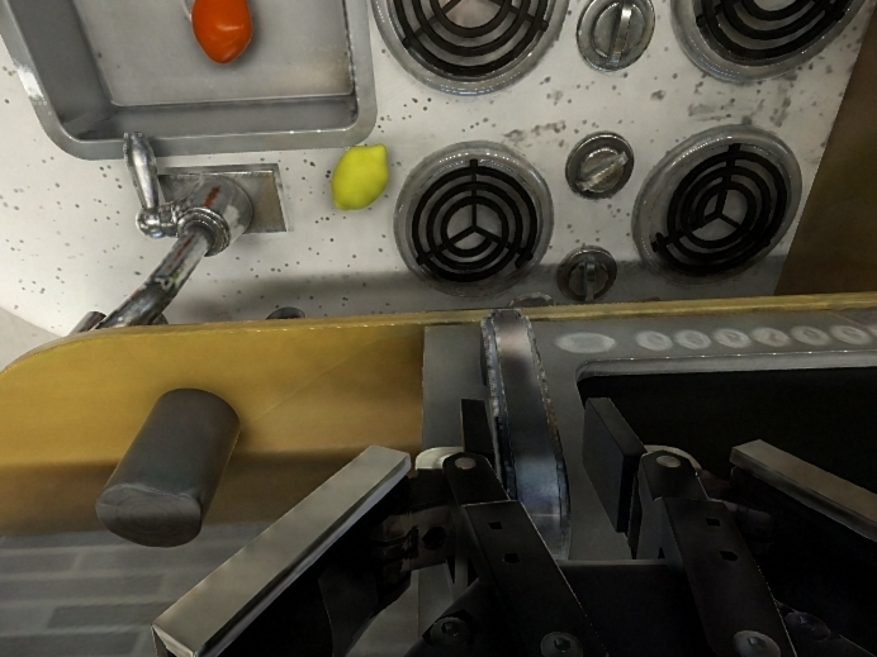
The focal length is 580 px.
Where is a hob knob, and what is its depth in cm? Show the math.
Position in the image: (612, 33)
Opposite edges: (603, 7), (634, 49)
Apparent size = √((634 - 603)² + (49 - 7)²) = 52 px
Physical size ≈ 3.5 cm
Distance from the camera = focal length · physical size / apparent size = 580 · 3.5 / 52 = 39.0 cm
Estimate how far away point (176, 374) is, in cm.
27.3
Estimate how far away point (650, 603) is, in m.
0.088
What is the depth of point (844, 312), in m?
0.258
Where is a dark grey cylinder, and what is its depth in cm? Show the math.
Position in the image: (184, 457)
Opposite edges: (132, 541), (219, 397)
Apparent size = √((219 - 132)² + (541 - 397)²) = 168 px
Physical size ≈ 7.2 cm
Distance from the camera = focal length · physical size / apparent size = 580 · 7.2 / 168 = 24.9 cm
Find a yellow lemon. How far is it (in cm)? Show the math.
Position in the image: (360, 182)
Opposite edges: (357, 145), (361, 208)
Apparent size = √((361 - 357)² + (208 - 145)²) = 63 px
Physical size ≈ 4.5 cm
Distance from the camera = focal length · physical size / apparent size = 580 · 4.5 / 63 = 41.4 cm
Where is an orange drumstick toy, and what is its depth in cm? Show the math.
Position in the image: (223, 5)
Opposite edges: (191, 23), (249, 13)
Apparent size = √((249 - 191)² + (23 - 13)²) = 59 px
Physical size ≈ 4.5 cm
Distance from the camera = focal length · physical size / apparent size = 580 · 4.5 / 59 = 44.2 cm
